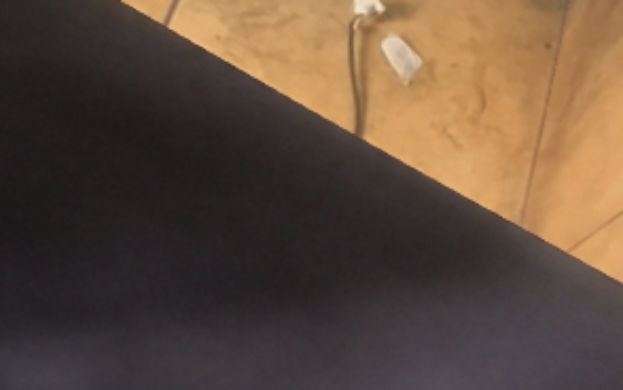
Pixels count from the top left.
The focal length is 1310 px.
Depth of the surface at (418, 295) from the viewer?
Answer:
approx. 170 mm
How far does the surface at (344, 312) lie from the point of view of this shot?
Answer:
approx. 162 mm
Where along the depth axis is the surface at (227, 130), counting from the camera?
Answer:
approx. 176 mm
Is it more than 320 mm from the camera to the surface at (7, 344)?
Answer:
no
